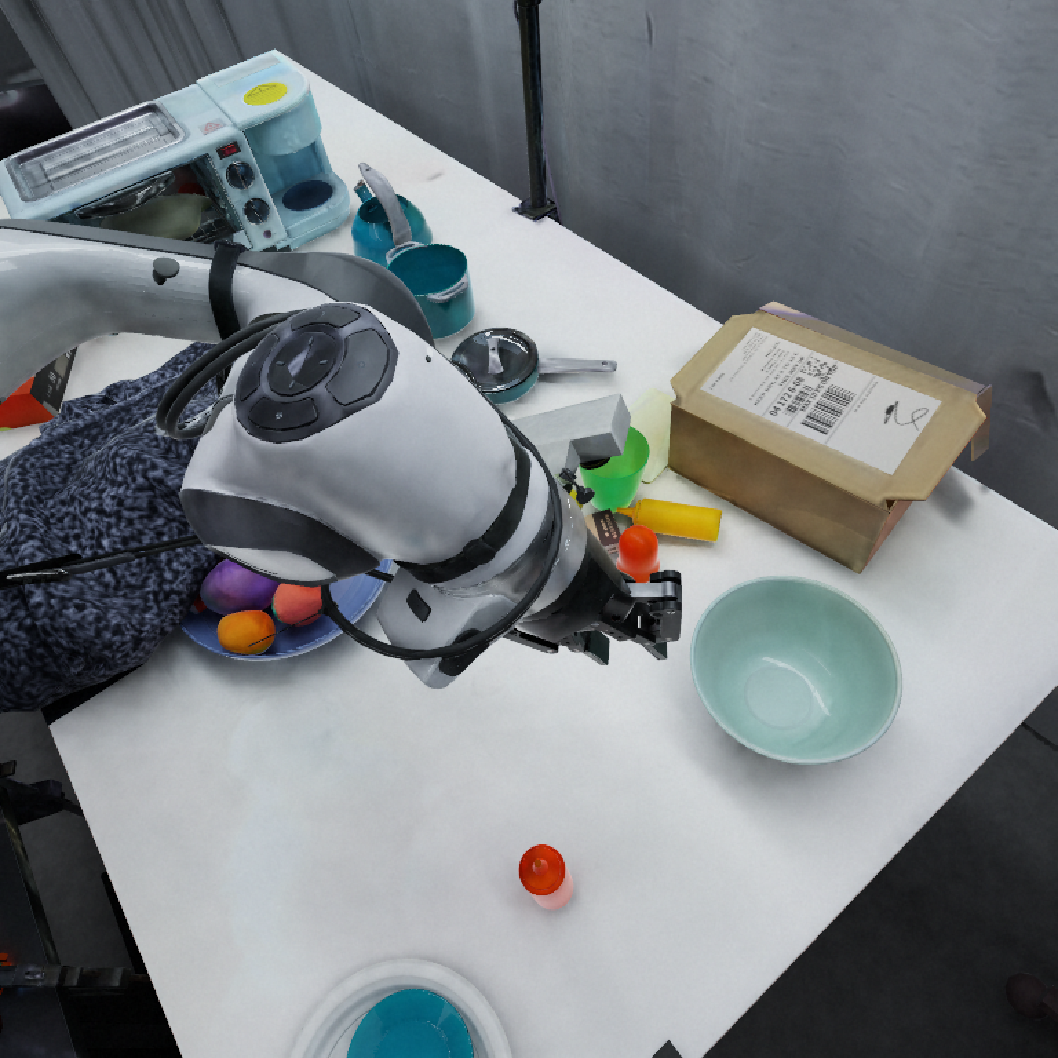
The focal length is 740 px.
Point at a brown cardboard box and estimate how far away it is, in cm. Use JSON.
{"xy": [865, 445], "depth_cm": 69.5}
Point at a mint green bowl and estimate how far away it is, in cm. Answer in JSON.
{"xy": [799, 706], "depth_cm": 66.5}
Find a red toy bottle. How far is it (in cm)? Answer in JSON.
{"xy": [542, 858], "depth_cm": 54.3}
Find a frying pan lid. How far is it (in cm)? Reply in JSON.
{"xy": [509, 360], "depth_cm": 94.1}
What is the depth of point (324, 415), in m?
0.276
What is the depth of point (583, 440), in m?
0.434
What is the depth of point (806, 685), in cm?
67.5
